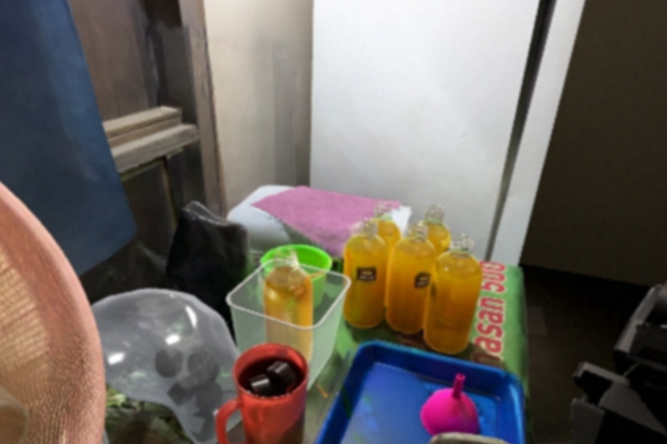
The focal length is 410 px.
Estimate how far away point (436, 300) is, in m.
0.542
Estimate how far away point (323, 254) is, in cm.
67.5
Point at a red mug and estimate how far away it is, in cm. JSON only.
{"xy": [285, 424], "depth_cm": 40.4}
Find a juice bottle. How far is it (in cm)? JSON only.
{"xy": [366, 244], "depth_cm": 56.5}
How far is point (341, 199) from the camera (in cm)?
82.8
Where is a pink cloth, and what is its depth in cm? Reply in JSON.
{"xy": [338, 222], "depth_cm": 74.5}
